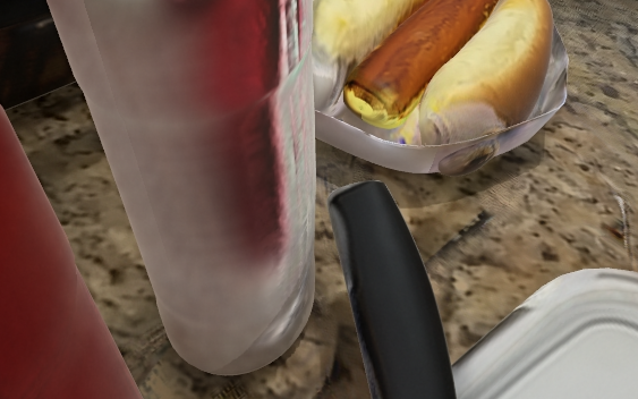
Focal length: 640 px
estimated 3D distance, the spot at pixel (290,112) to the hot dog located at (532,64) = 171 millimetres
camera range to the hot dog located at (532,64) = 287 millimetres
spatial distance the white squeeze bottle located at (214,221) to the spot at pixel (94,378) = 58 millimetres
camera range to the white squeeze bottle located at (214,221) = 172 millimetres
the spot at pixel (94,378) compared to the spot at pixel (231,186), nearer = The spot at pixel (94,378)
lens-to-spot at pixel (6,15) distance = 318 millimetres
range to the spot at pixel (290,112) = 161 millimetres
